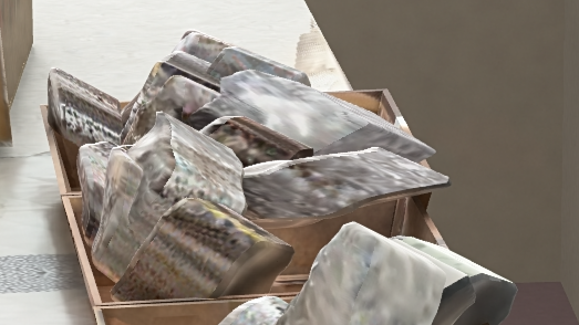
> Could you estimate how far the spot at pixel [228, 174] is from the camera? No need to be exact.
2.6 m
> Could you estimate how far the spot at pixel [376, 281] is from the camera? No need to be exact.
2.3 m
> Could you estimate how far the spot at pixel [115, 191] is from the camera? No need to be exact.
2.6 m
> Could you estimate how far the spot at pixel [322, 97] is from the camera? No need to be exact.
2.8 m
